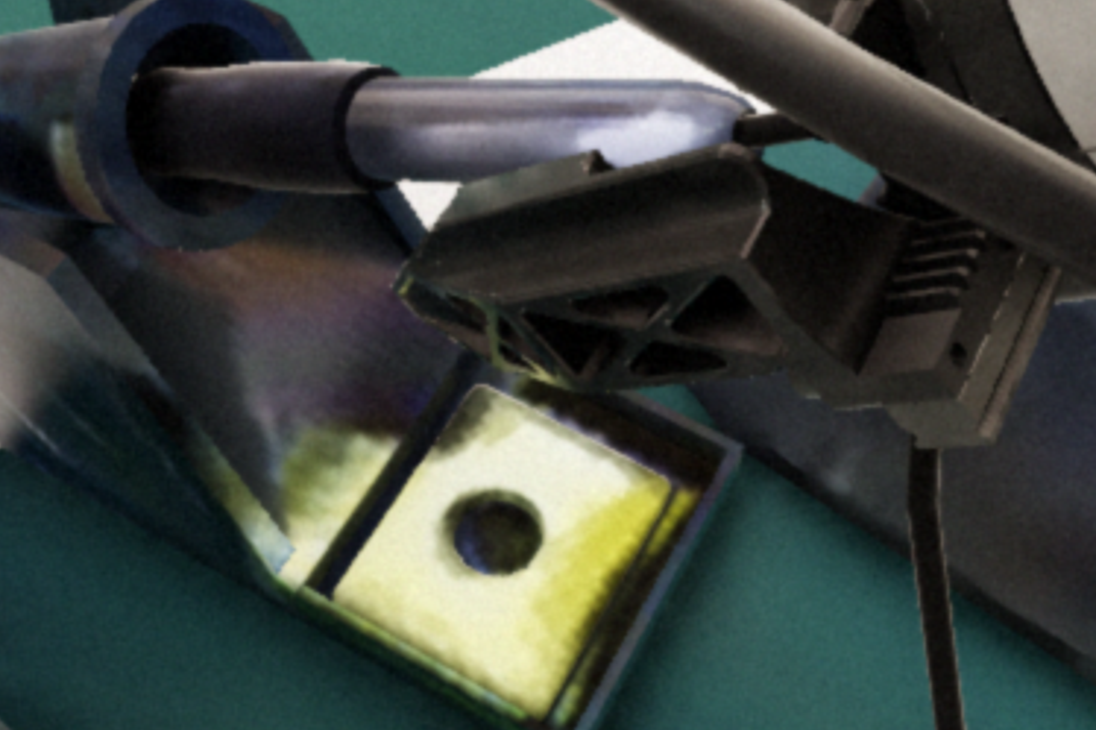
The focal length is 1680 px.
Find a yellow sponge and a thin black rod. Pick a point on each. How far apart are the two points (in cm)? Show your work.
Yellow sponge: at (593, 485), depth ≈ 35.4 cm
Thin black rod: at (933, 587), depth ≈ 23.7 cm
Gap across the image ≈ 4.3 cm
Depth gap = 35.4 − 23.7 = 11.7 cm
Distance = √(gap across the image² + depth gap²) = √(4.3² + 11.7²) = 12.5 cm
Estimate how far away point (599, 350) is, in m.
0.191
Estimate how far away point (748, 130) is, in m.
0.218
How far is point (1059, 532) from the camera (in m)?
0.346
